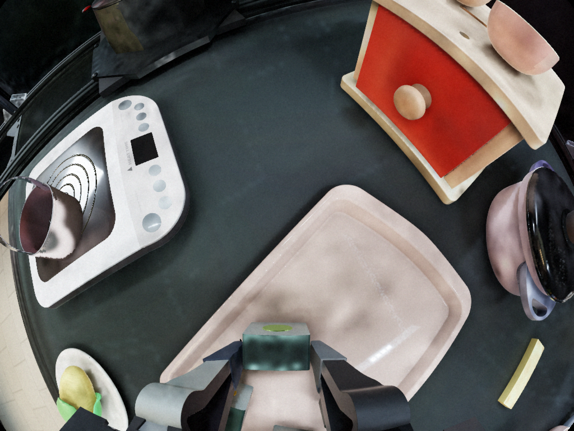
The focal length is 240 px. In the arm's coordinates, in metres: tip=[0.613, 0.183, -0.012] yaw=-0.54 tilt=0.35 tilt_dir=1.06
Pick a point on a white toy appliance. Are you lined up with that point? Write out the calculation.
White toy appliance: at (141, 158)
Spot straight below the gripper: (278, 342)
Offset right in the image ≈ -0.106 m
Offset up in the image ≈ 0.126 m
Image right, in the arm's axes = (cos(yaw), sin(yaw)) = (cos(-0.54), sin(-0.54)) = (0.858, -0.514)
Image up, in the arm's axes = (-sin(yaw), cos(yaw)) = (0.514, 0.858)
Move = offset right × image right + offset up × image up = -0.106 × (0.858, -0.514) + 0.126 × (0.514, 0.858) = (-0.026, 0.163) m
Goal = tip + move = (0.613, 0.183) + (-0.026, 0.163) = (0.587, 0.346) m
Length of the move = √((-0.026)² + 0.163²) = 0.165 m
Lined up (within 0.02 m)? 0.165 ≥ 0.02, so no
